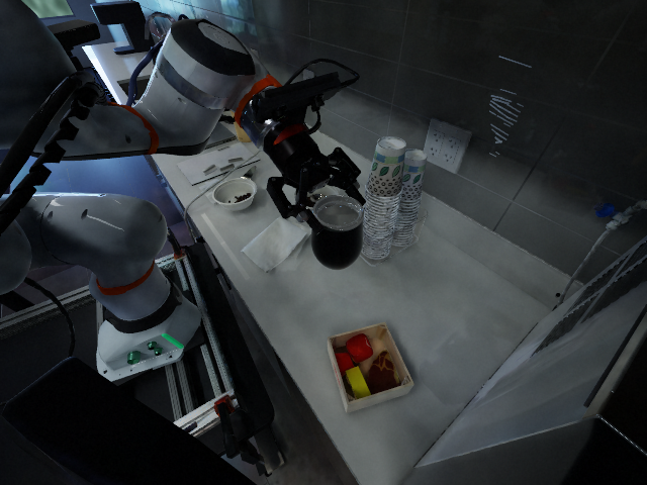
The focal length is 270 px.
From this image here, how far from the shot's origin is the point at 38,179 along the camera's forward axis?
7.28 inches

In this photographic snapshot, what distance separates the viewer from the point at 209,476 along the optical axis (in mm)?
141

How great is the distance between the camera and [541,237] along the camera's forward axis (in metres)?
0.62

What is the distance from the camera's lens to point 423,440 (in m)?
0.50

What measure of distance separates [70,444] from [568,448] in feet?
0.89

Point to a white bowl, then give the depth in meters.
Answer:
(228, 189), 1.001 meters

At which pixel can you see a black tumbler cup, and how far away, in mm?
[339, 243], 409 mm

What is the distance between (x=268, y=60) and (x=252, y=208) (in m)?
0.73

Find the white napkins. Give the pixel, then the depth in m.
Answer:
(267, 255), 0.801 m

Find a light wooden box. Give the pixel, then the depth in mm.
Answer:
(375, 334), 622 mm

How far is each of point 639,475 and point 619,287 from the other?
0.28m

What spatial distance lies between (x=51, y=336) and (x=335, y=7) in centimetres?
118.8

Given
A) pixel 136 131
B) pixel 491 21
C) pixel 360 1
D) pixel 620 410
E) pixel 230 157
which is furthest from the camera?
pixel 230 157

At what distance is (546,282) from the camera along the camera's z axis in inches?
25.85

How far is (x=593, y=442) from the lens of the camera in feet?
0.46

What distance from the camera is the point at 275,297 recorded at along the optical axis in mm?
715

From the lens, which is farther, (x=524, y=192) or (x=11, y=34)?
(x=524, y=192)

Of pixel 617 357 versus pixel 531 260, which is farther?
pixel 531 260

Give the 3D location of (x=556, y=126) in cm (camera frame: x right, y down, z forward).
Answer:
(44.0, -21.9, 51.3)

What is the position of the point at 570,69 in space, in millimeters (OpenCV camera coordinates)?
(422, -296, 463)

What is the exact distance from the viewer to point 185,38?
0.31m
